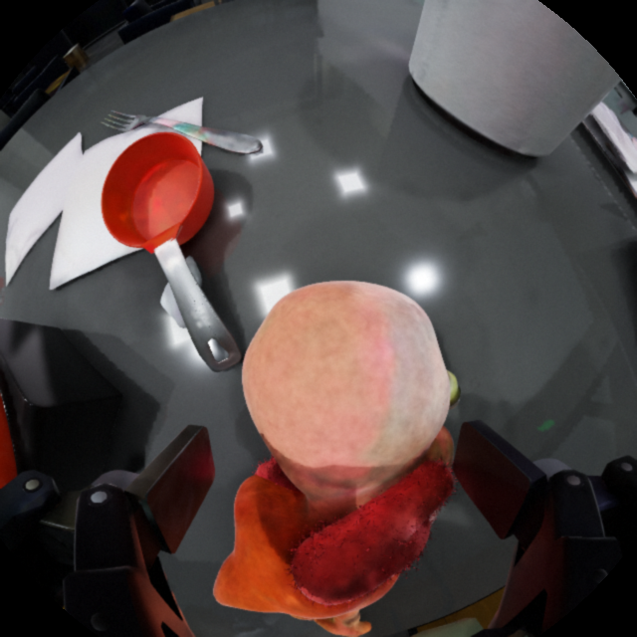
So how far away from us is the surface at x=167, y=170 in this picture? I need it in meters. 0.141
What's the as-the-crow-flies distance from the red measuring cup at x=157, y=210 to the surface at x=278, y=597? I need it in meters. 0.214
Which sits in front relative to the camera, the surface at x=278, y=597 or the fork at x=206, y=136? surface at x=278, y=597
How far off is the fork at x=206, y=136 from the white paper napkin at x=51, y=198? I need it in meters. 0.206
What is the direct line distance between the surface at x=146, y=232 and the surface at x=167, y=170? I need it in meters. 0.045
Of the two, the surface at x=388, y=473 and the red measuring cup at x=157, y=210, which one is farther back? red measuring cup at x=157, y=210
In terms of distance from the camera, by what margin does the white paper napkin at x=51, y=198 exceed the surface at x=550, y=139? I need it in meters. 0.044
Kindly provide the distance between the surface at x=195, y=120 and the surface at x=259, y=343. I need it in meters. 0.212
